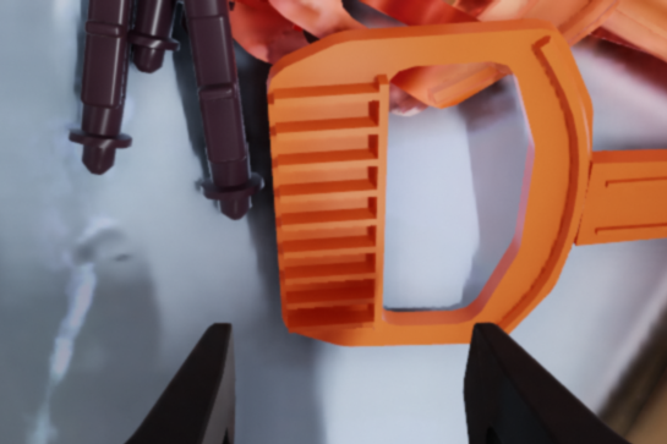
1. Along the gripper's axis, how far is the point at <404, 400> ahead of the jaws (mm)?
34 millimeters.
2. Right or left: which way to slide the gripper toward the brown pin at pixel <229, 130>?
Left.
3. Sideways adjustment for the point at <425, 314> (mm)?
Right: 18 millimeters.
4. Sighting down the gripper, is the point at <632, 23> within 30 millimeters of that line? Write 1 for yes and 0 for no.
0
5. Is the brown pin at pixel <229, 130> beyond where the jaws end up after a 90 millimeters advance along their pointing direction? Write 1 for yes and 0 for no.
0
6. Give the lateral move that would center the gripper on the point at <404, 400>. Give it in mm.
Right: 15 millimeters.
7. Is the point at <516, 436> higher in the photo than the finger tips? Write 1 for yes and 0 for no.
0.
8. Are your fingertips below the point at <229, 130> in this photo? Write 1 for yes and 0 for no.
1.
